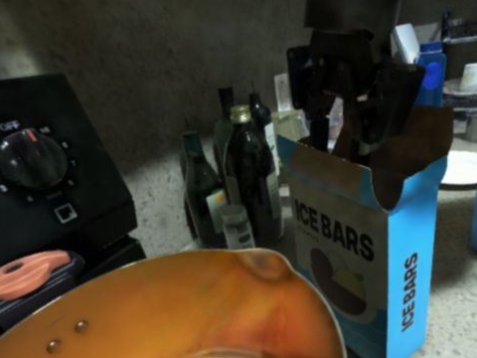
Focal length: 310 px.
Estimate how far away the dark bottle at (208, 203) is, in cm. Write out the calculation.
True size: about 21.7 cm
Edge pixels: (188, 132), (220, 245)
Apparent size = sqrt((220 - 188)^2 + (245 - 132)^2) = 117 px
Distance = focal length * true size / apparent size = 310 * 21.7 / 117 = 57.5 cm
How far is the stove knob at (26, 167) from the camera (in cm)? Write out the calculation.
True size: about 5.0 cm
Edge pixels: (17, 185), (44, 136)
Apparent size = sqrt((44 - 17)^2 + (185 - 136)^2) = 56 px
Distance = focal length * true size / apparent size = 310 * 5.0 / 56 = 27.7 cm
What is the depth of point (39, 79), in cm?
28.8
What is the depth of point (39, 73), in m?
0.381
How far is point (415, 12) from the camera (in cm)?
126.6
